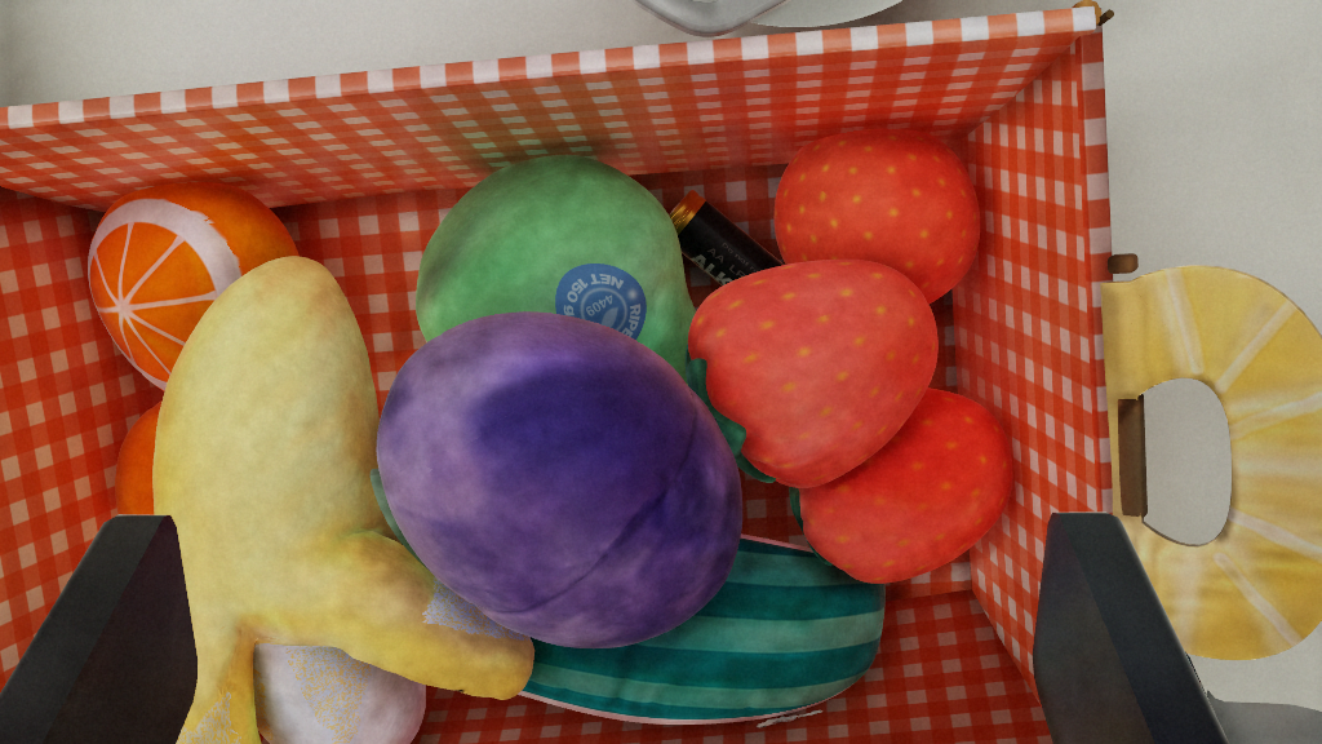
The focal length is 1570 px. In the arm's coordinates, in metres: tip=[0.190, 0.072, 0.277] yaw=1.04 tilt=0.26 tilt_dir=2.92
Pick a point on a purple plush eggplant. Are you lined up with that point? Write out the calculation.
Purple plush eggplant: at (604, 437)
Where the gripper would land: (715, 260)
Gap right in the image ≈ -0.017 m
Gap up in the image ≈ -0.022 m
Image right, in the arm's axes = (cos(yaw), sin(yaw)) = (cos(1.04), sin(1.04)) = (0.506, 0.862)
Image up, in the arm's axes = (-sin(yaw), cos(yaw)) = (-0.862, 0.506)
Move = gap right * image right + gap up * image up = -0.017 * (0.506, 0.862) + (-0.022) * (-0.862, 0.506) = (0.010, -0.026) m
Target = tip + move = (0.190, 0.072) + (0.010, -0.026) = (0.200, 0.046) m
Distance to move = sqrt(0.010^2 + (-0.026)^2) = 0.028 m
Lined up (within 0.02 m)? 0.028 >= 0.02, so no
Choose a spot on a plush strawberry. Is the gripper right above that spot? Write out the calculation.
Plush strawberry: at (757, 355)
Where the gripper would land: (715, 260)
Gap right in the image ≈ 0.011 m
Gap up in the image ≈ -0.011 m
Image right, in the arm's axes = (cos(yaw), sin(yaw)) = (cos(1.04), sin(1.04)) = (0.506, 0.862)
Image up, in the arm's axes = (-sin(yaw), cos(yaw)) = (-0.862, 0.506)
Move = gap right * image right + gap up * image up = 0.011 * (0.506, 0.862) + (-0.011) * (-0.862, 0.506) = (0.015, 0.004) m
Target = tip + move = (0.190, 0.072) + (0.015, 0.004) = (0.205, 0.076) m
Distance to move = sqrt(0.015^2 + 0.004^2) = 0.016 m
Lined up (within 0.02 m)? 0.016 < 0.02, so yes
